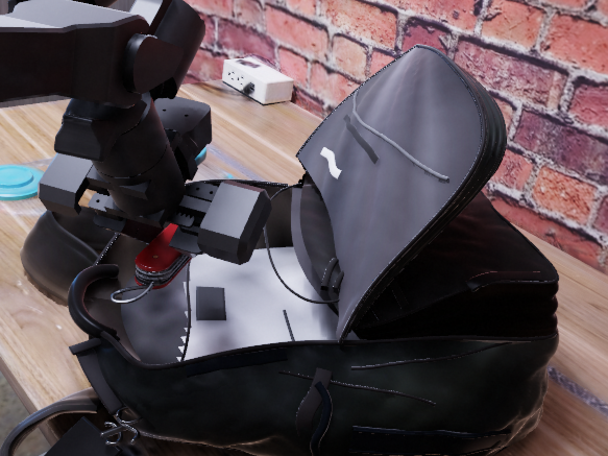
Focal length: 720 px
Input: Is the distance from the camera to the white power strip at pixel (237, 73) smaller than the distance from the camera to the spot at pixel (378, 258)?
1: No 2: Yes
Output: 1
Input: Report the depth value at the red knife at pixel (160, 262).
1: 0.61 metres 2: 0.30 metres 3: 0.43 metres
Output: 1
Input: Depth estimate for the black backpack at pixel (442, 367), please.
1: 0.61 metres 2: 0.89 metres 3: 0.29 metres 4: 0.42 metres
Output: 1
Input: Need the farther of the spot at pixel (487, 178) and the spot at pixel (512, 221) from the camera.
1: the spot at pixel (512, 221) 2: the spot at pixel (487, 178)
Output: 1
